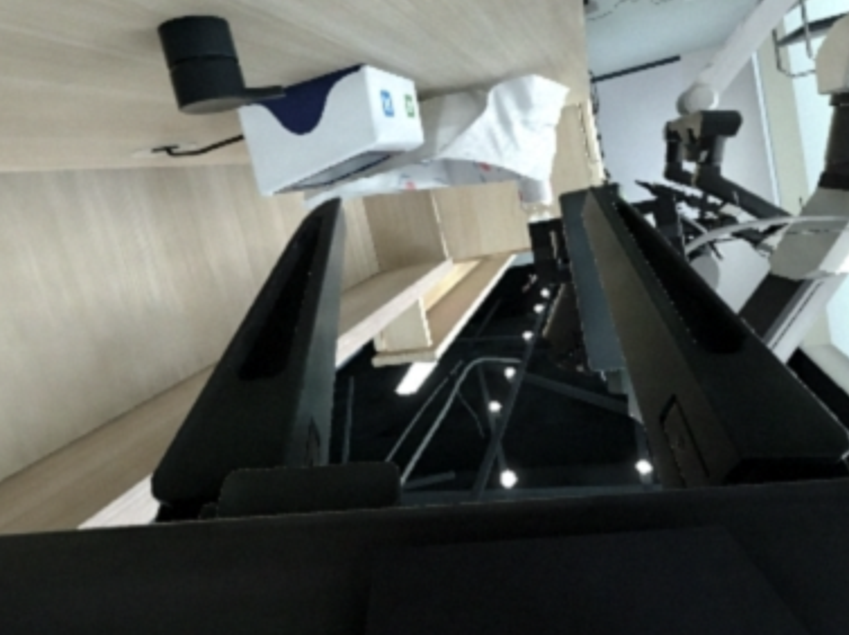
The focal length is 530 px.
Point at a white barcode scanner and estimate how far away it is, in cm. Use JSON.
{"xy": [338, 129], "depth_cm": 36.6}
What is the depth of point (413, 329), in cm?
114.4
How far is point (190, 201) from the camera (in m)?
0.64
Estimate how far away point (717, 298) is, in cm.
9.1
